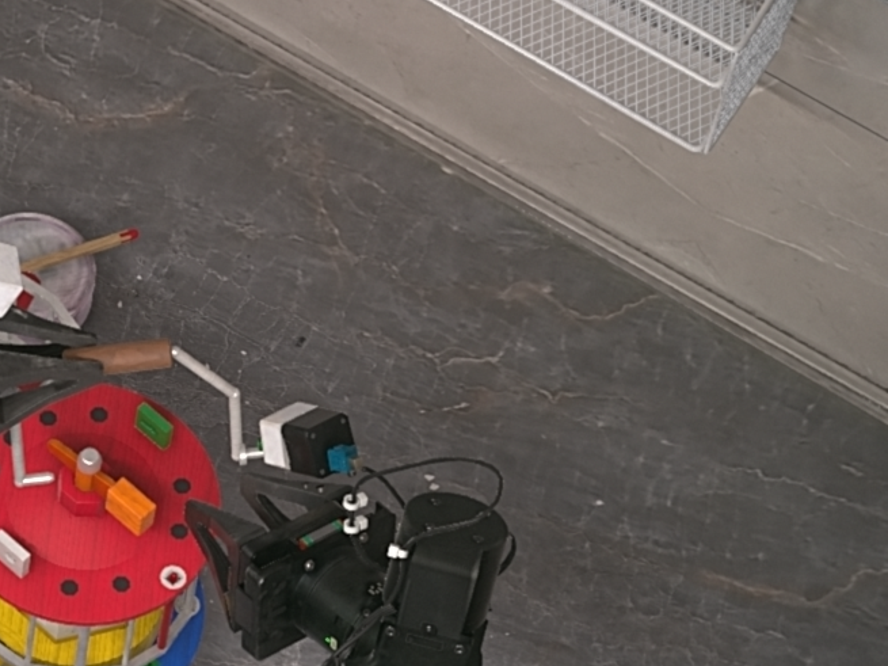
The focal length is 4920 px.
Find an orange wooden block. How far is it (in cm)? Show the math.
Pixel: (143, 516)
Endpoints: (94, 474), (151, 524)
Span in pixels = sqrt((151 - 94)^2 + (524 - 474)^2) = 76 px
True span ≈ 4.5 cm
Depth = focal length * true span / span in pixels = 4920 * 4.5 / 76 = 291.3 cm
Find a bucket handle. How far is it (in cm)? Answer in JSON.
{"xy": [134, 358], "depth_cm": 272.6}
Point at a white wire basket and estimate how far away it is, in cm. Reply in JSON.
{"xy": [777, 11], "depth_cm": 293.1}
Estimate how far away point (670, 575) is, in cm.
317.8
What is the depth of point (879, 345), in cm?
325.4
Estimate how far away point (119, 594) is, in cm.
291.9
